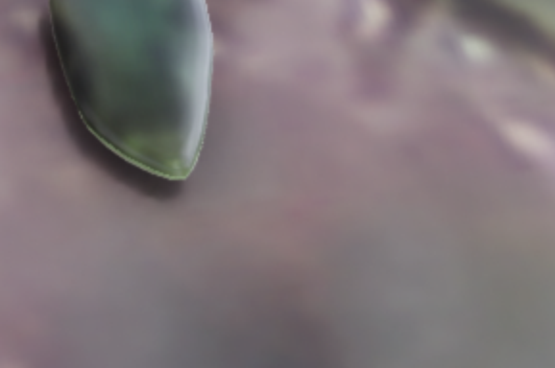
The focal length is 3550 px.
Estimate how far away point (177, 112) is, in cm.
49.9
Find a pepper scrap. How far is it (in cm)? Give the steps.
Position in the image: (144, 69)
Edges: (65, 78), (212, 42)
Span in the image = √((212 − 65)² + (78 − 42)²) = 151 px
Real span ≈ 2.3 cm
Distance from the camera = focal length × real span / span in the image = 3550 × 2.3 / 151 = 54.1 cm
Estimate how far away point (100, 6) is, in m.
0.51
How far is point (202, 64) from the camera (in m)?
0.51
